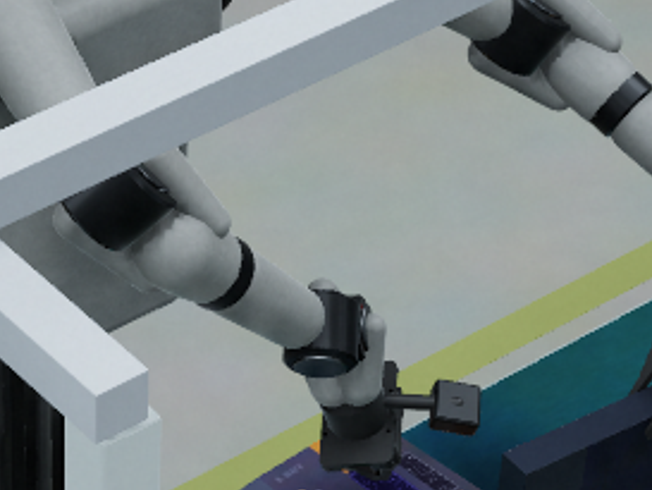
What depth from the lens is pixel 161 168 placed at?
2.975 m

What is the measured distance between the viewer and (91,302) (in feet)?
11.170

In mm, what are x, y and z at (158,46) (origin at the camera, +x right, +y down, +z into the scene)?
(-143, -169, 3232)

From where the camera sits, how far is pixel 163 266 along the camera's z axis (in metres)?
2.993

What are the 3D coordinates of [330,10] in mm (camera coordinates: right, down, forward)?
(3, -152, 2448)

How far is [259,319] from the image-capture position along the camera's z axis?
3094 millimetres

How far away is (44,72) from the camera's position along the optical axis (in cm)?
299.5

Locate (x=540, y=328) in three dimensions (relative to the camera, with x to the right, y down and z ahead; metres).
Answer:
(0.281, 0.109, 4.920)

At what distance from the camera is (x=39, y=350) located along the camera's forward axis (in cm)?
224.5

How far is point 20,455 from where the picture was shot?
364.4 cm

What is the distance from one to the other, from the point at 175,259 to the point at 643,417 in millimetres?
533

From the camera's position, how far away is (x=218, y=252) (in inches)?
118.62

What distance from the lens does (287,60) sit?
7.943 feet
